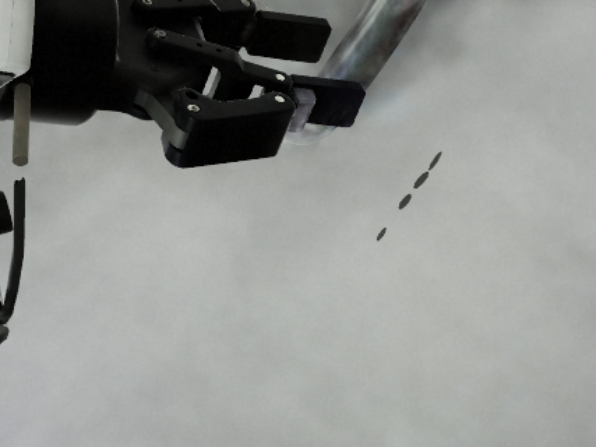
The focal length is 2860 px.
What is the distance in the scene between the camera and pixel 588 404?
1480 mm

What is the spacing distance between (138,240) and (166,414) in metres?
0.10

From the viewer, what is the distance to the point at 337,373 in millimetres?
1476

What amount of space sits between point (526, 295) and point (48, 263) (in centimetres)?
24.4

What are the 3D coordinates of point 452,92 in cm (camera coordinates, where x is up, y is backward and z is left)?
(6.4, -139.5, -7.6)

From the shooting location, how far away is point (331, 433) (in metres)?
1.50

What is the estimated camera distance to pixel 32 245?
1.45m

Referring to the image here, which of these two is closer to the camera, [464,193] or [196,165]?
[196,165]

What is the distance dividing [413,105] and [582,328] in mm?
154

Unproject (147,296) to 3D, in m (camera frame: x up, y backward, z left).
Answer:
(-0.037, -1.458, 0.077)

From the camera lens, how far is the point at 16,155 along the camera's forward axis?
1.19m

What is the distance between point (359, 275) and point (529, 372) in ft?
0.34

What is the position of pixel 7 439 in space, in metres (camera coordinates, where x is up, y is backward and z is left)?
(-0.113, -1.504, 0.153)

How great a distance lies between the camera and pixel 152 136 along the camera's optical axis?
55.62 inches

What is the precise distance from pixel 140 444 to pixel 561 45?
1.039ft

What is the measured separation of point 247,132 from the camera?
4.083 feet

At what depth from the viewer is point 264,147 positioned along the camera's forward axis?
125.9 cm

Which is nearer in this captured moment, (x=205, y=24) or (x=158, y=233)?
(x=205, y=24)

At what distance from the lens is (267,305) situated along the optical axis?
1458 mm

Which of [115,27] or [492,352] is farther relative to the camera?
[492,352]

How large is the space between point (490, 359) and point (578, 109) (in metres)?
0.15
